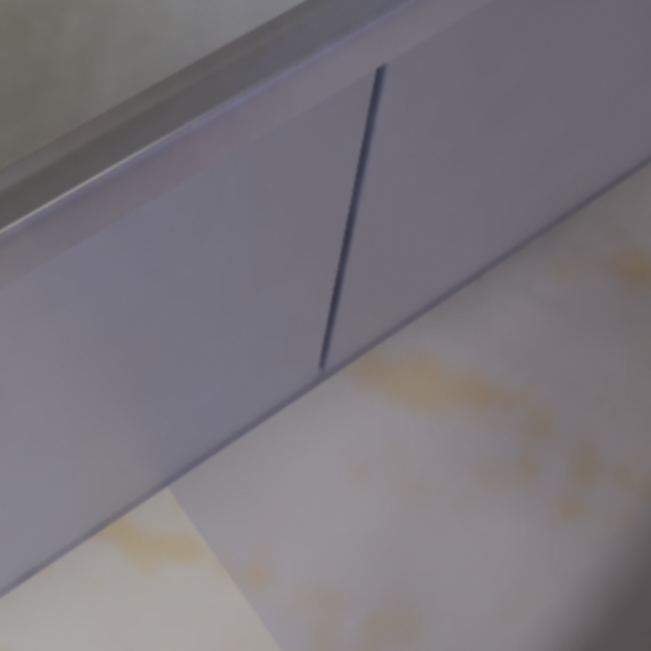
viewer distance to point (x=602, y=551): 115.6 centimetres.
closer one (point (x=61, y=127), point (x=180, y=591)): Point (x=61, y=127).
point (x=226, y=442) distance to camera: 115.5 centimetres.
